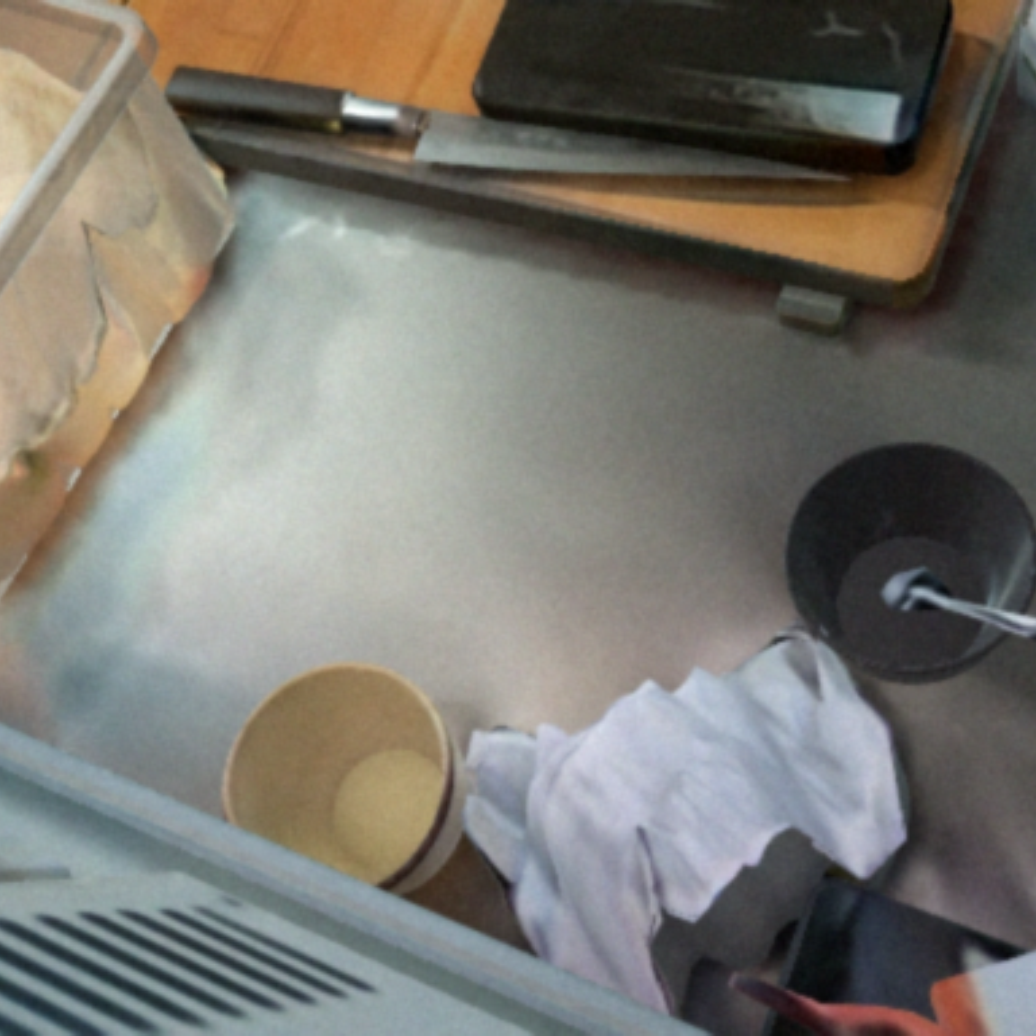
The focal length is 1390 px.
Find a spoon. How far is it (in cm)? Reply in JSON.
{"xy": [913, 586], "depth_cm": 59.0}
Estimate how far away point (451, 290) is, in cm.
73.7
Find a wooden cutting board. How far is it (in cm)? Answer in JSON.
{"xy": [821, 222], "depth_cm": 65.2}
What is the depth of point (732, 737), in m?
0.55
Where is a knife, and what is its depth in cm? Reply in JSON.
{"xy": [438, 133], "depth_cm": 71.5}
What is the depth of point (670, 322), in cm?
69.6
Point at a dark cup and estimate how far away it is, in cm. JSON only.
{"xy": [918, 513], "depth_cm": 60.6}
